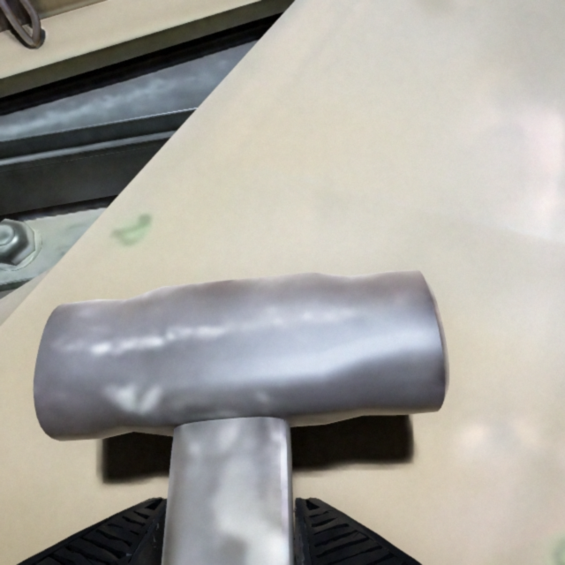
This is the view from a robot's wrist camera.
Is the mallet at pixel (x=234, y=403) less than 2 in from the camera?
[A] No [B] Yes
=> [A]
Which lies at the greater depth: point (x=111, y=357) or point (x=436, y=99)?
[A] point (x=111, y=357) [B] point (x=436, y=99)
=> [B]
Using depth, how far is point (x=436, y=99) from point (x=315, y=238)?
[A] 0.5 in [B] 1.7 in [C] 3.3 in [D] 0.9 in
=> [C]
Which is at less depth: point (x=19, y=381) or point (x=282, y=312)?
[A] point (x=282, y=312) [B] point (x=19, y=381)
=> [A]
